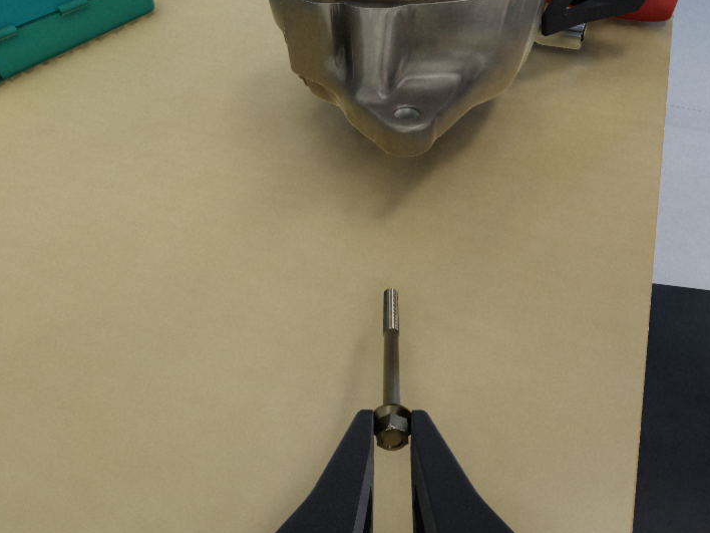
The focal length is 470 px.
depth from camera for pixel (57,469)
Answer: Approximately 154 mm
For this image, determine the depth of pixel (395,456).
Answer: Approximately 148 mm
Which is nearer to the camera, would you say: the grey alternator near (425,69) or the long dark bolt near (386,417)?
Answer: The long dark bolt
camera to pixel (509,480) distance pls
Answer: Approximately 141 mm
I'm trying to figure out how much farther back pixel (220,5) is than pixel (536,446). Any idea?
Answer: Approximately 290 mm
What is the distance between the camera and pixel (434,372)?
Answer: Approximately 167 mm
